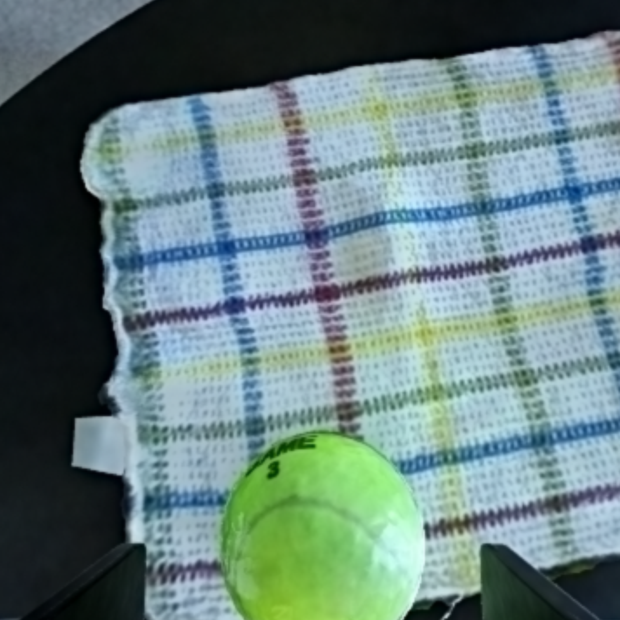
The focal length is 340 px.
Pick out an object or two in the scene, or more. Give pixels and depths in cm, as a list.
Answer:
- tennis ball [356,540]: 8.0 cm

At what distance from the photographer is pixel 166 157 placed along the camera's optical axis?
0.18 meters

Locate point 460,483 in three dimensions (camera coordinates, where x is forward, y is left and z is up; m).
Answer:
(0.143, -0.069, -0.082)

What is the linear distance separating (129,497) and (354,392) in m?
0.11

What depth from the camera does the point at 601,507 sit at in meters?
0.14

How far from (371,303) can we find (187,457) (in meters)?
0.11

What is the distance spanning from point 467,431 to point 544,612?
10.0 centimetres

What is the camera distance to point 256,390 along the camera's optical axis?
0.15 meters

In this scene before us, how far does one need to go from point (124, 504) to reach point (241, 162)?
16.8 centimetres

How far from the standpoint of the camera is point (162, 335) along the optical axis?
16.1 cm

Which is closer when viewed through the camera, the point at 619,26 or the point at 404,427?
the point at 404,427

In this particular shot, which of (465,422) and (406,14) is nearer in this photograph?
(465,422)

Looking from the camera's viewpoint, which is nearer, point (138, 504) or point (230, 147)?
point (138, 504)

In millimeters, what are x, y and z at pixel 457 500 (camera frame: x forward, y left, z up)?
(141, -67, -89)

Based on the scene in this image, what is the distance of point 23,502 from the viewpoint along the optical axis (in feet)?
0.48

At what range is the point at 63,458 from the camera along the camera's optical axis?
15.1cm

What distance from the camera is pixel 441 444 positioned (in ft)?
0.48

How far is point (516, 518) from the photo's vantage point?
0.456ft
